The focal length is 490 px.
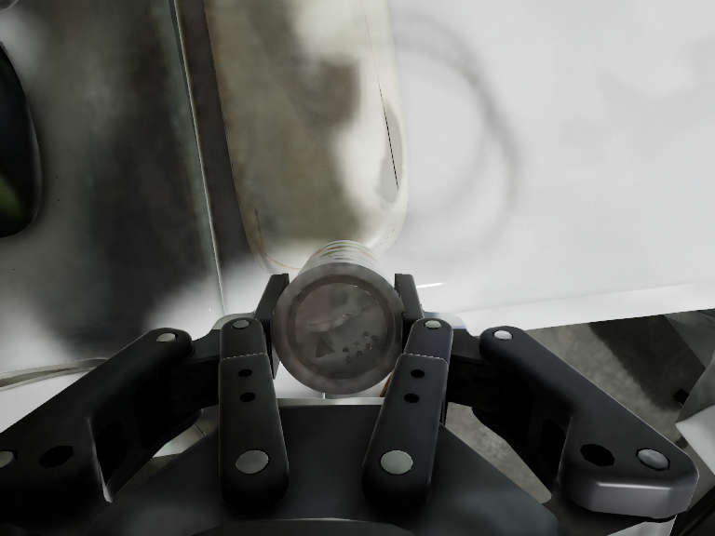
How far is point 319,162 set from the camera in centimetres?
35.4

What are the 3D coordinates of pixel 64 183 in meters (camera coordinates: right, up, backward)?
(-0.220, 0.063, -0.369)

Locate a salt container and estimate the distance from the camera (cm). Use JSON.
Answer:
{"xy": [324, 332], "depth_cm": 15.3}

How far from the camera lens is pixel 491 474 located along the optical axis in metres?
0.09

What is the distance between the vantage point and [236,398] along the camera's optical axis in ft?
0.33

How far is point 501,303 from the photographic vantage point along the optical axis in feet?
1.26

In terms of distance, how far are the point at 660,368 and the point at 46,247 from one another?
1.46 m

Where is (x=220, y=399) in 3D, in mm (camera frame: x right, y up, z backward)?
(-29, -28, -103)

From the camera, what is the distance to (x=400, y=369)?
0.364 ft

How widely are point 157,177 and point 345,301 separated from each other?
0.902ft

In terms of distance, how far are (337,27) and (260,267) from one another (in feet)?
0.59

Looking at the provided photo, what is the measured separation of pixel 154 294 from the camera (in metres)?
0.38

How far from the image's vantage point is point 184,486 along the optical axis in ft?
0.29

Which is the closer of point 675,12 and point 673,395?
point 675,12

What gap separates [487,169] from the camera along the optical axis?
361mm

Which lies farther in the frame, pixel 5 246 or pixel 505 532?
pixel 5 246

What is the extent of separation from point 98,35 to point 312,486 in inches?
15.09

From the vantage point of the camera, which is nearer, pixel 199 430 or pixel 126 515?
pixel 126 515
